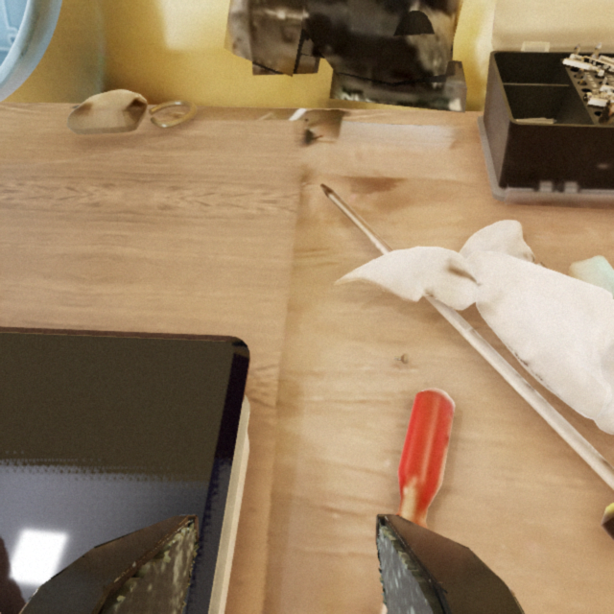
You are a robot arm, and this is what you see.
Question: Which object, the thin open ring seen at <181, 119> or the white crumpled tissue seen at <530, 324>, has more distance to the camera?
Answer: the thin open ring

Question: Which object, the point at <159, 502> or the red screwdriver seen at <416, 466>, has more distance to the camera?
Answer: the red screwdriver seen at <416, 466>

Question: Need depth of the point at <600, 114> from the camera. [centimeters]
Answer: 23.3 cm

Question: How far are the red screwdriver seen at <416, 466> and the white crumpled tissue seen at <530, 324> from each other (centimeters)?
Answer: 7.0 cm

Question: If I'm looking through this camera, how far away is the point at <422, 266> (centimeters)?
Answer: 19.6 cm

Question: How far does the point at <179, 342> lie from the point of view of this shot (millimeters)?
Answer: 161 mm

